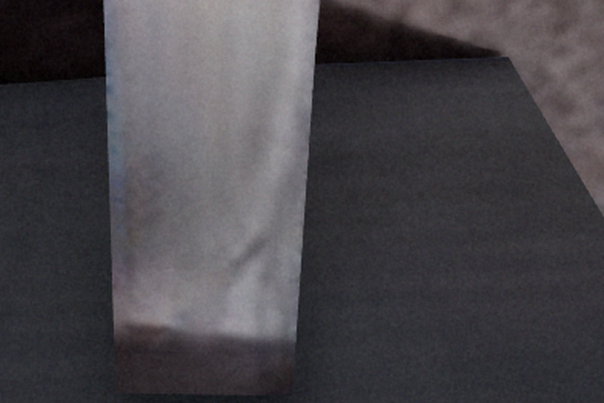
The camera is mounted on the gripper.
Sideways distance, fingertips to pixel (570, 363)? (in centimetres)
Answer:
Right 5.9cm.
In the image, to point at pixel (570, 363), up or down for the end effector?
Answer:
Down.
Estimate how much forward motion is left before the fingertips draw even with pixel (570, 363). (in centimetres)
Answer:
6.7cm.
